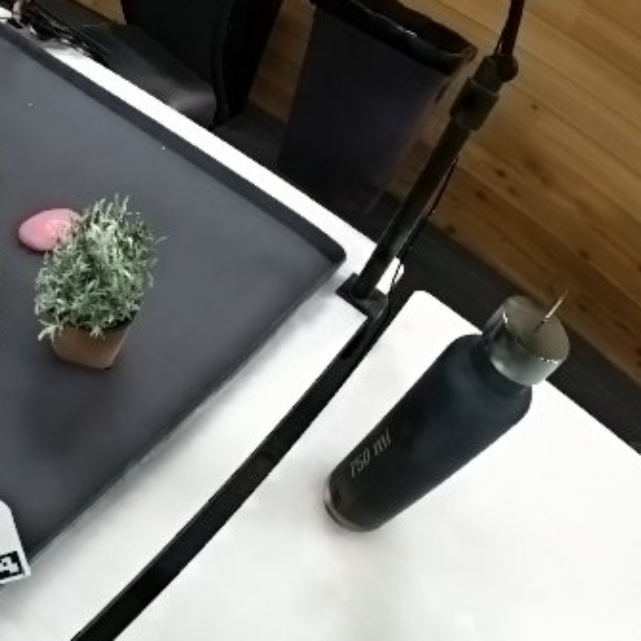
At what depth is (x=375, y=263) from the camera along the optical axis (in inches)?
24.64

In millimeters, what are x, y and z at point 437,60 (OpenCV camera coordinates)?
(372, -767, 1538)

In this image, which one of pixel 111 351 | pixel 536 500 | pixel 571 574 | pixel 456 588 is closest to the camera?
pixel 111 351

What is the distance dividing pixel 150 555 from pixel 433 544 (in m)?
0.266

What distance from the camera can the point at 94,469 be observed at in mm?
424

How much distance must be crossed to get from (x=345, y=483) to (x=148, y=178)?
45.1cm

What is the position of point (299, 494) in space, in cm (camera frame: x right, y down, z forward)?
(-1.6, 15.9, 49.5)

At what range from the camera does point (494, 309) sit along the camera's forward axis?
206.1cm

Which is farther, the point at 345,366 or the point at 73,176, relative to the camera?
the point at 345,366

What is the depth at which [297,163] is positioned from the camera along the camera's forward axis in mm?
2060

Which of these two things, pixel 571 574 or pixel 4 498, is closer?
pixel 4 498

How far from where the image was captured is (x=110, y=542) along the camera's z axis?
395 mm

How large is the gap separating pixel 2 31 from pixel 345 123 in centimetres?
126.6

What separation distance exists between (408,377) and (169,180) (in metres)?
0.385

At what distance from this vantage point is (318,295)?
653 millimetres

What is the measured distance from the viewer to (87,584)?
0.367m

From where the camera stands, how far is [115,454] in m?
0.440
